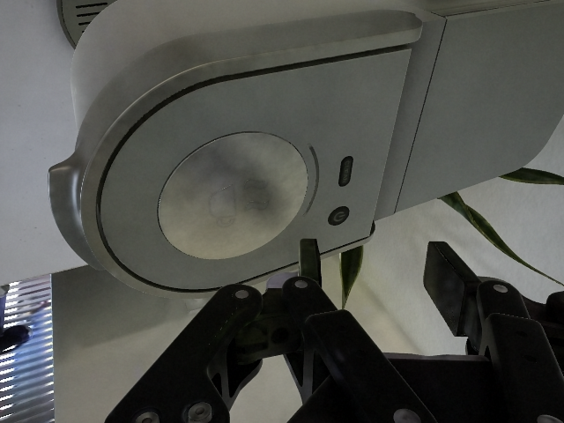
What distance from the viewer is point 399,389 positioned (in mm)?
75

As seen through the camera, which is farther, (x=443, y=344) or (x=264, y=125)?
(x=443, y=344)

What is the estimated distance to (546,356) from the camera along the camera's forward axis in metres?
0.085

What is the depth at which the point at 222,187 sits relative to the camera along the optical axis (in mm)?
145

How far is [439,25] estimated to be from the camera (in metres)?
0.159

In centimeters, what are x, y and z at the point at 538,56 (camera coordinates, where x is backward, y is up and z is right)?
(-19.8, 7.9, 13.1)

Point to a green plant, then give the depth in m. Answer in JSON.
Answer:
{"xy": [453, 199], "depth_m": 0.316}

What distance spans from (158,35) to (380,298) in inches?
38.40

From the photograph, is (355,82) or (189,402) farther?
(355,82)

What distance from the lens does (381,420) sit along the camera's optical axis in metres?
0.068

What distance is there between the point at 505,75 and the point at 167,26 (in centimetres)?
16.4

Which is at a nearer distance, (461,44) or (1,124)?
(461,44)

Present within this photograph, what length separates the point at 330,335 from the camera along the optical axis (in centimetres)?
9.1

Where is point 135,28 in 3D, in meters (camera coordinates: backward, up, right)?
(-0.156, 0.074, -0.059)

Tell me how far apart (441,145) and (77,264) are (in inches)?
18.96

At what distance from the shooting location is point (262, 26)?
138 millimetres

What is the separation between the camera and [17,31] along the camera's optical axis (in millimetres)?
336

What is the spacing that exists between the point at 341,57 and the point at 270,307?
0.089 meters
